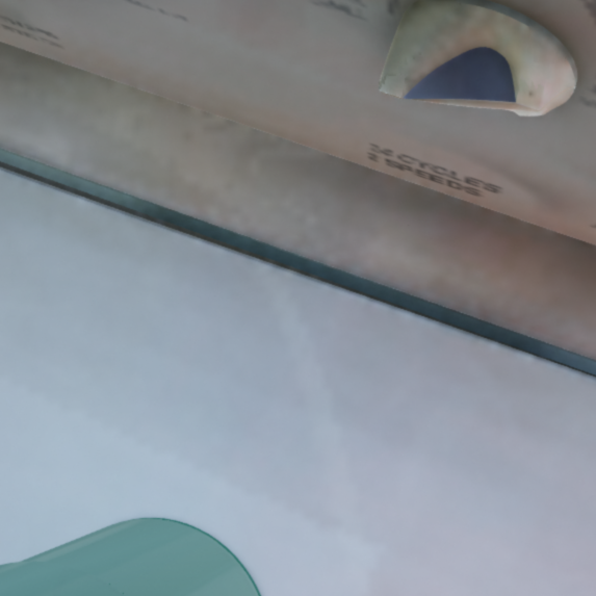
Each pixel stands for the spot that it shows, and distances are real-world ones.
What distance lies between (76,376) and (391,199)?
0.110 m

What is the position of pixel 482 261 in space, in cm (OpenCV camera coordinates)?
(5.2, -1.0, 37.0)

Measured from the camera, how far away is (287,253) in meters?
0.391

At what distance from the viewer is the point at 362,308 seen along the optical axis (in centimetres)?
37.9

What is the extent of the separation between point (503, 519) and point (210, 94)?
144mm

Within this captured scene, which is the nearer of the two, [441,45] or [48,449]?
[441,45]

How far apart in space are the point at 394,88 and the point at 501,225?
10.3 centimetres

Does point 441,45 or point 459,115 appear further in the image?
point 459,115

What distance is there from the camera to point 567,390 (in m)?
0.366

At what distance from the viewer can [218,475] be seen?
1.274ft

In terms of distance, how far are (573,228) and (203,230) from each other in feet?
0.373

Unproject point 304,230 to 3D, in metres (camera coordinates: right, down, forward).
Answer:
(0.002, -0.020, 0.384)

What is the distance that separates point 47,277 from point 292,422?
8.9cm

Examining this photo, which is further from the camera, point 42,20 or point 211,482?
point 211,482

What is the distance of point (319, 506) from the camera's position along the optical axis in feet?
1.250

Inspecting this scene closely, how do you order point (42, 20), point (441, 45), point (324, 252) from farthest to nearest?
point (324, 252)
point (42, 20)
point (441, 45)

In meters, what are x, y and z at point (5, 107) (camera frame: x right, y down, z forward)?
(-0.091, -0.059, 0.406)

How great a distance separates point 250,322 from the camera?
387 millimetres

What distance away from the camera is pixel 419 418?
1.230ft

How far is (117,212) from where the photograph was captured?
0.398 m

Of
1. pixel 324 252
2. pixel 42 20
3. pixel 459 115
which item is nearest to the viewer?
pixel 459 115

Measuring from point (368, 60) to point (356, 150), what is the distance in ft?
0.187

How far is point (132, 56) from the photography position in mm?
357
